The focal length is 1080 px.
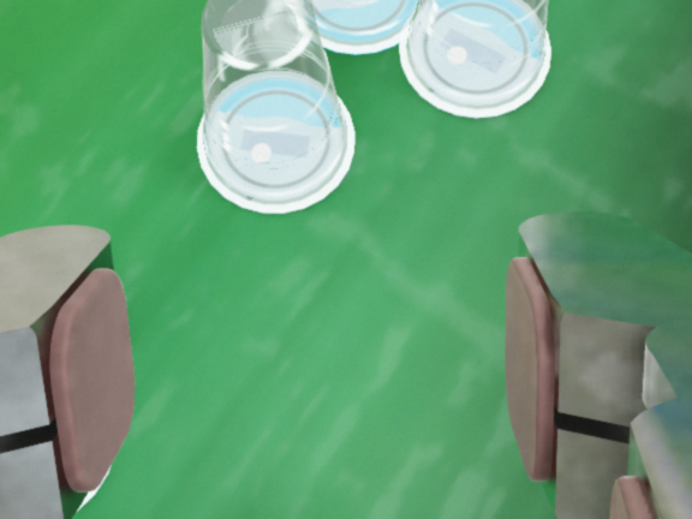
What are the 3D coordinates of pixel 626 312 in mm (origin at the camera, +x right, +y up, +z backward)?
(38, -7, -143)

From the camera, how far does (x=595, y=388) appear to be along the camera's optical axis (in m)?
0.145

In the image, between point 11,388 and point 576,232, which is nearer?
point 11,388

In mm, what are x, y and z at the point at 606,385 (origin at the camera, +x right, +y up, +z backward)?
(35, -17, -144)

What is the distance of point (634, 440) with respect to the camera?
0.111 meters

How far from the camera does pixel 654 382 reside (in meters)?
0.127

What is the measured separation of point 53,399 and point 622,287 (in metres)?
0.082

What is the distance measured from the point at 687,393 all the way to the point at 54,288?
3.63 inches

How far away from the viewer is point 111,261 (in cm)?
18.1

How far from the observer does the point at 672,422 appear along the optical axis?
0.112 meters

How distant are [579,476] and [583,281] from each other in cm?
2.8

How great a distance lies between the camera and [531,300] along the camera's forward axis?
15.4 cm

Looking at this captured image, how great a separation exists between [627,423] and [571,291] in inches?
0.78

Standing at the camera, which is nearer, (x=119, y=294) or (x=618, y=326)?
(x=618, y=326)

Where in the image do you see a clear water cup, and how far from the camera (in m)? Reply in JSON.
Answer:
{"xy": [264, 118], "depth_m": 0.367}

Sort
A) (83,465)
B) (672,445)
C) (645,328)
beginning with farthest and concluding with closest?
(83,465) > (645,328) > (672,445)

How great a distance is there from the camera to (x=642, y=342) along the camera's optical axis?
0.459ft

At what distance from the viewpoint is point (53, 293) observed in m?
0.159
